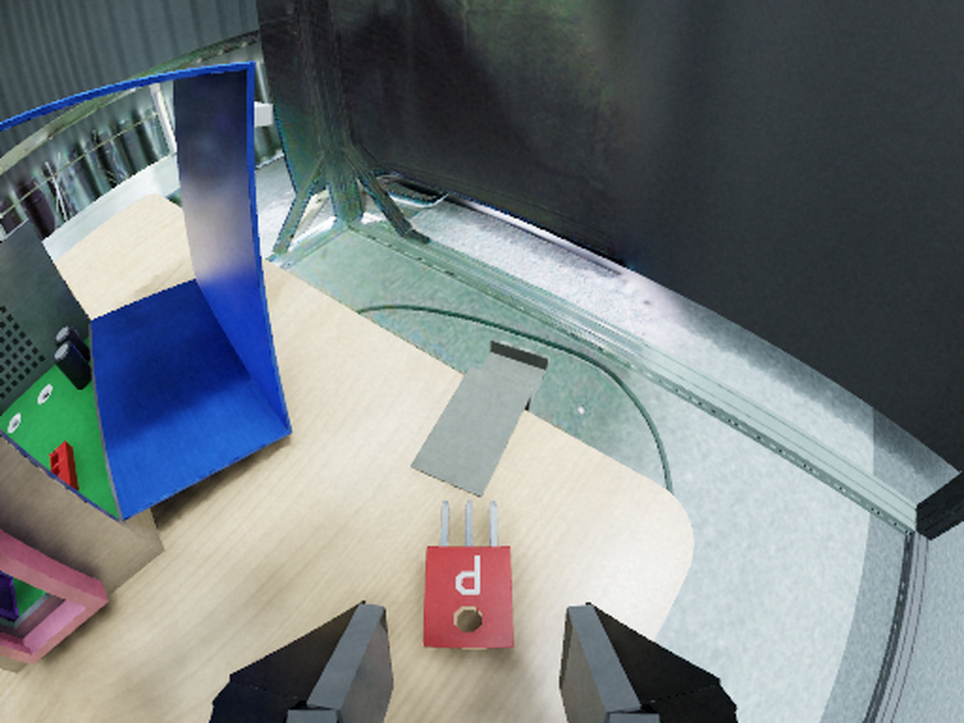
The horizontal offset in the image from the tool tip to the case is 5.3 inches left.
Of the red transistor and point (32,353), the fingers are closer to the red transistor.
In the pointing direction, the distance still to close between the jaws and the case is 2.1 inches.
Compared with the jaws, point (433,688) is off to the left.
Straight-line range from the fingertips to point (671,582): 2.9 inches.
Only counting the approach direction, point (433,688) is forward of the fingertip plane by 0.6 inches.
